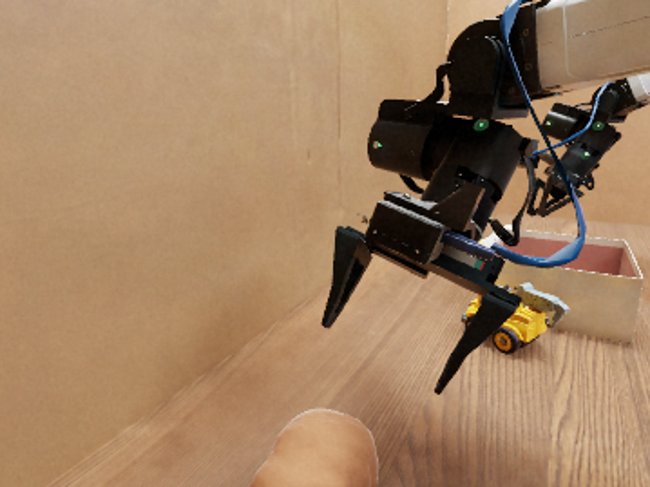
depth reading for the yellow toy truck @ x=529, y=330 = 48.3 cm.
the point at x=205, y=315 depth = 48.5 cm.
depth reading for the point at x=60, y=391 = 35.3 cm.
the point at x=294, y=138 distance to camera = 58.8 cm.
greater camera distance (the point at x=142, y=49, the point at x=372, y=377) = The point at x=372, y=377.
